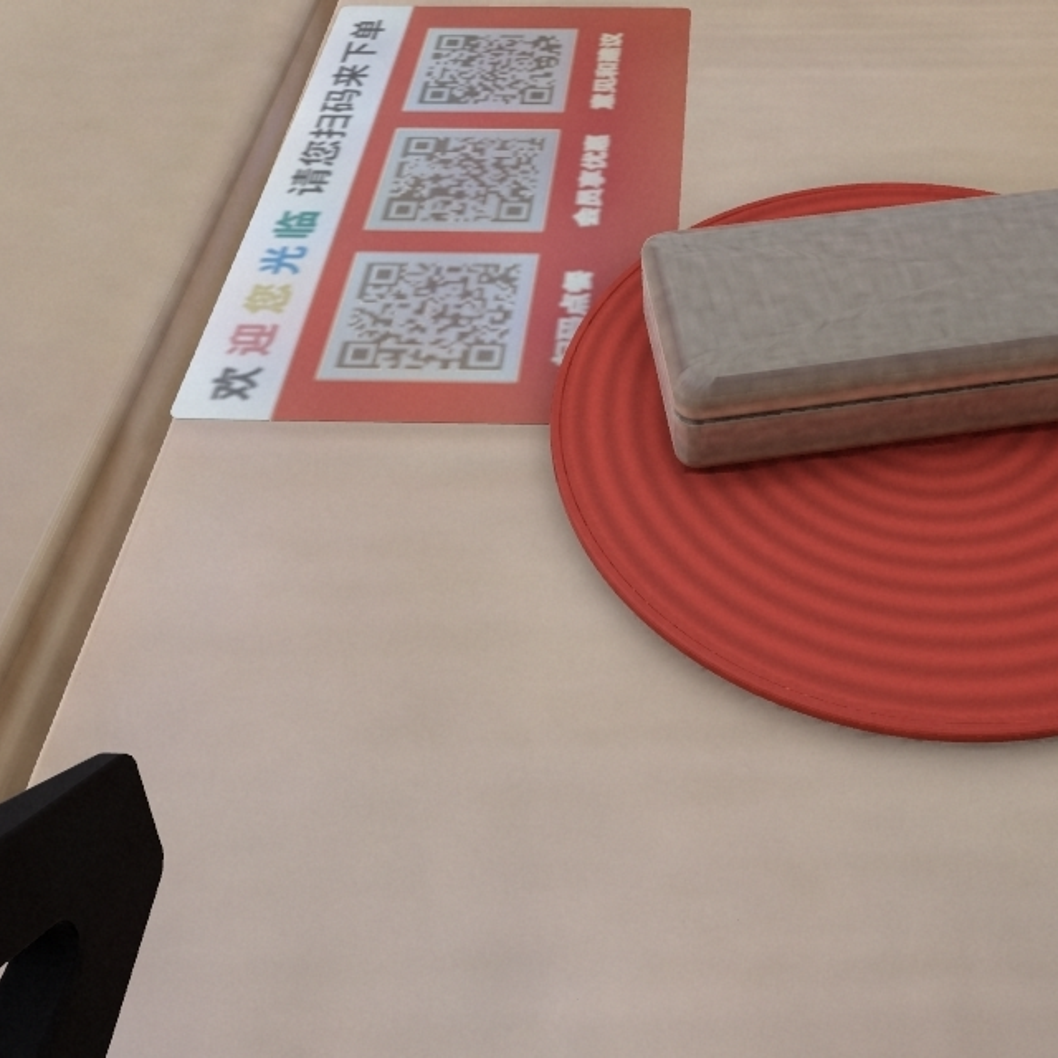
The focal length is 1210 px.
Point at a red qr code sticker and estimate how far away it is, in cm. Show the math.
Location: (538, 149)
Opposite edges: (254, 210), (679, 217)
Size in the image = sqrt((679 - 254)**2 + (217 - 210)**2) = 425 px
Real size ~ 12.1 cm
Distance = focal length * real size / size in the image = 1210 * 12.1 / 425 = 34.4 cm
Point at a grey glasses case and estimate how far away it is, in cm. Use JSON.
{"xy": [1020, 293], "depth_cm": 27.4}
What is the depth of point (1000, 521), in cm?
26.6
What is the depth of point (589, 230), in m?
0.339
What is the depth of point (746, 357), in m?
0.262
